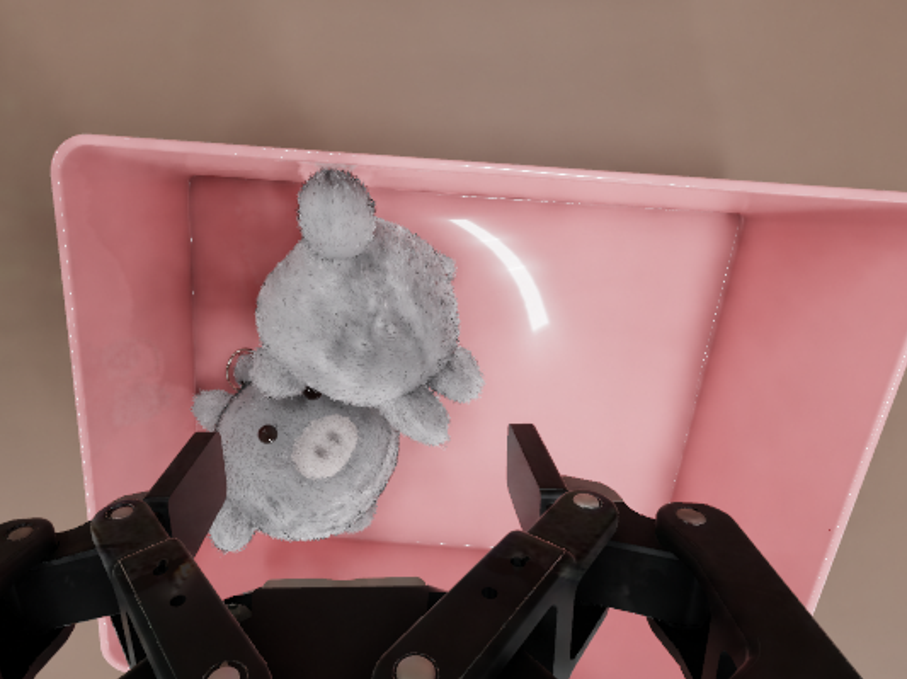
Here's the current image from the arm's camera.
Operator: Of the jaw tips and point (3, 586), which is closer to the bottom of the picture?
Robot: Point (3, 586)
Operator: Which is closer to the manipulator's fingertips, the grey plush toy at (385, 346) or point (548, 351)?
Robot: The grey plush toy at (385, 346)
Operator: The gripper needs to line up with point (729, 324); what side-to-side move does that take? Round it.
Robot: 0.19 meters right
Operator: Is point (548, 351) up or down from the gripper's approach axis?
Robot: Down
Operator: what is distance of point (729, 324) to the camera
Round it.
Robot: Roughly 0.29 meters
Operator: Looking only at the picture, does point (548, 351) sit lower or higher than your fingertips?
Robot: Higher
